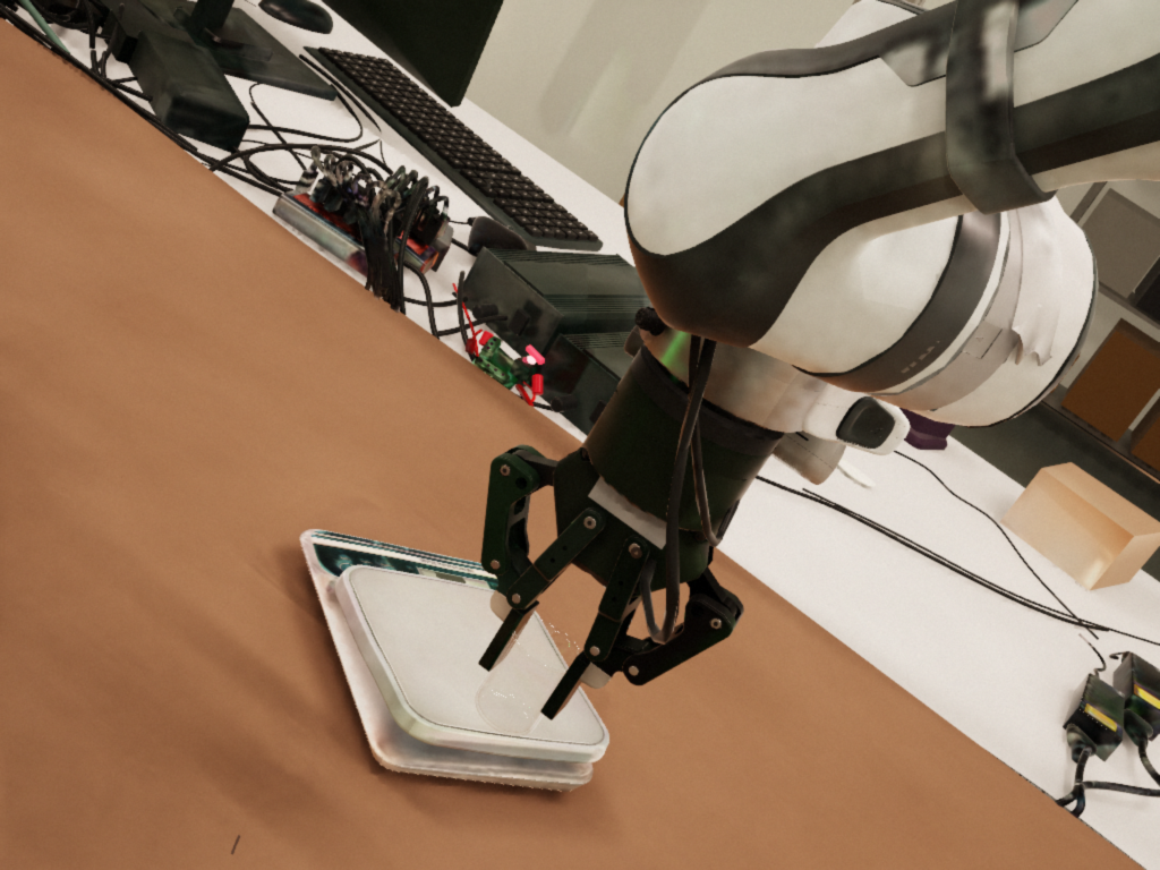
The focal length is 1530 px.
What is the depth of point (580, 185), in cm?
206.3
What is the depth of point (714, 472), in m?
0.661
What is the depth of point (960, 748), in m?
1.219
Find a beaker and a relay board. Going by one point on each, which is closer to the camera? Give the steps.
Beaker: pixel (517, 694), depth ≈ 73.3 cm
Relay board: pixel (502, 373), depth ≈ 136.1 cm
Compare the depths: 73.3 < 136.1
Closer: beaker
